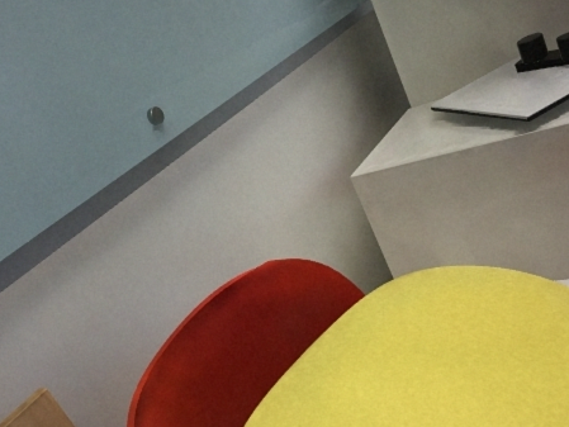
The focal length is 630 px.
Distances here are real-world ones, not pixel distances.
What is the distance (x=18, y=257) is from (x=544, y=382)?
648mm

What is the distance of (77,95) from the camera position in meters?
0.79

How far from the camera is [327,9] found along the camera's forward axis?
4.393ft

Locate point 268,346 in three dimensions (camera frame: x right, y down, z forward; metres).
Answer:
(-0.016, 0.128, 0.593)

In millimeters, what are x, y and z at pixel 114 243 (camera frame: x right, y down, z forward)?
(-226, 42, 825)

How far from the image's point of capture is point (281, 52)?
1174mm

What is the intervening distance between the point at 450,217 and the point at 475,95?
22.0cm

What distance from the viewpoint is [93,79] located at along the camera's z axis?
81.3cm

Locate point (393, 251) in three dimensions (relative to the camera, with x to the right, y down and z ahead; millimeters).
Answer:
(193, 70, 1127)

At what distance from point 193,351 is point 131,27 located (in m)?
0.52

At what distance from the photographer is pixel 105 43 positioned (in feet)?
2.76

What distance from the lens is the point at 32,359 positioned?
0.70m

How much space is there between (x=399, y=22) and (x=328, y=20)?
0.15 m

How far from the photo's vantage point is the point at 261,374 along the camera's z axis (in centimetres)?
57.2

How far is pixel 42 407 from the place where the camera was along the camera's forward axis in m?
0.62

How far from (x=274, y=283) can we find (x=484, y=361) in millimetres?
454

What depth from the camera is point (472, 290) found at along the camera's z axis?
0.20 metres

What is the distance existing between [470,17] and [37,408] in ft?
3.30
